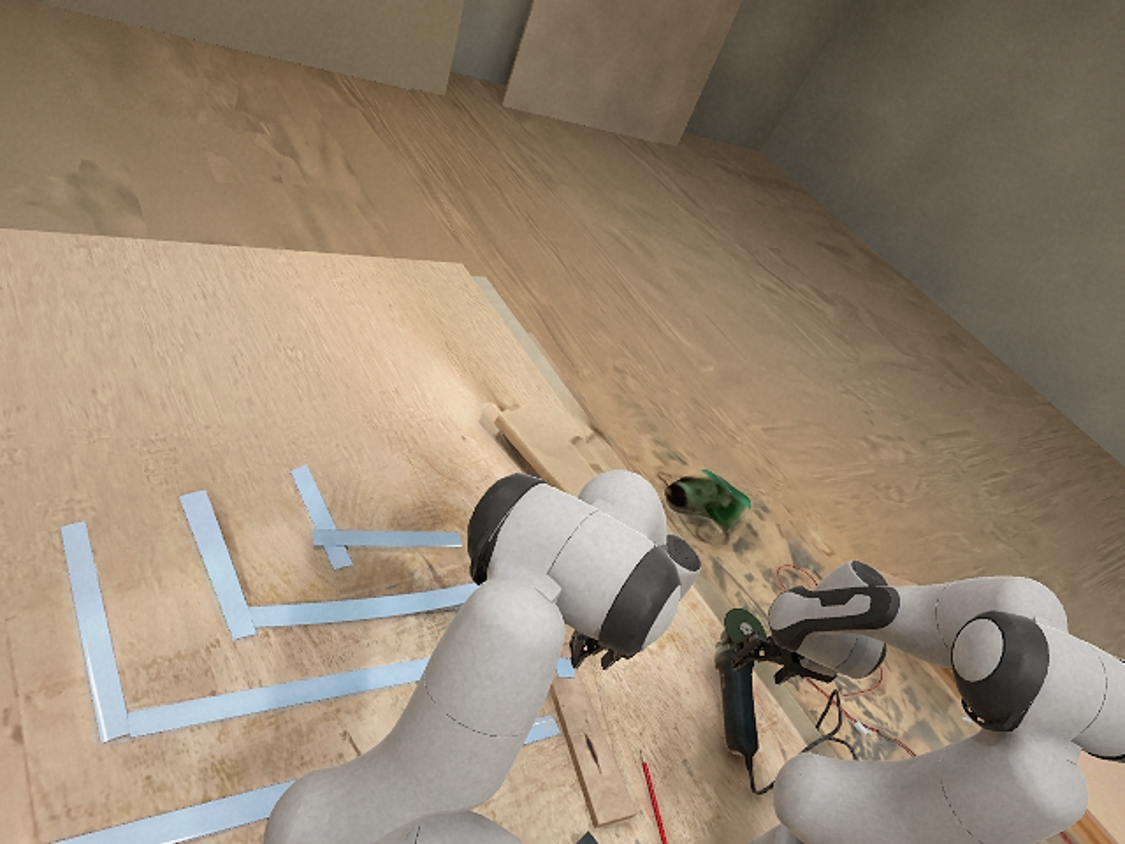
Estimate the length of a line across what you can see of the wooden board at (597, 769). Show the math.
True span ≈ 24.0 cm
Edge pixels: (567, 679), (615, 822)
Apparent span = sqrt((615 - 567)^2 + (822 - 679)^2) = 151 px
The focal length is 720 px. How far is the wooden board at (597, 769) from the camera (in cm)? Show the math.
Depth = focal length * true span / apparent span = 720 * 24.0 / 151 = 114.4 cm
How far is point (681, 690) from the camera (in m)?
1.404
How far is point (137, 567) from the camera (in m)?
1.135
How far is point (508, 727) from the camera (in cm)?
60.4
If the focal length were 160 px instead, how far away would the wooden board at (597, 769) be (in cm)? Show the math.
Depth = focal length * true span / apparent span = 160 * 24.0 / 151 = 25.4 cm
